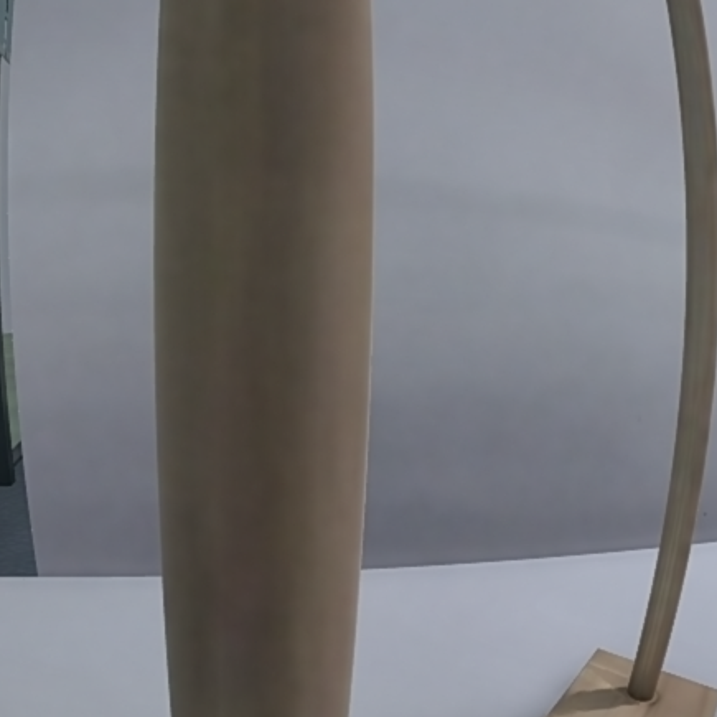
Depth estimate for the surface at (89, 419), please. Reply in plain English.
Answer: Approximately 74cm.
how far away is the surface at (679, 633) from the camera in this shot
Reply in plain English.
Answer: I'd say 37cm.
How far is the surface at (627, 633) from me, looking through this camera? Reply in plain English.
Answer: I'd estimate 37cm.
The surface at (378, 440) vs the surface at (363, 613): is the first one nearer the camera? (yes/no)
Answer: No
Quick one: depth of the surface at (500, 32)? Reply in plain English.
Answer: It's about 81cm away.
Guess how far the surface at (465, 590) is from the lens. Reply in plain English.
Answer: About 43cm from the camera.
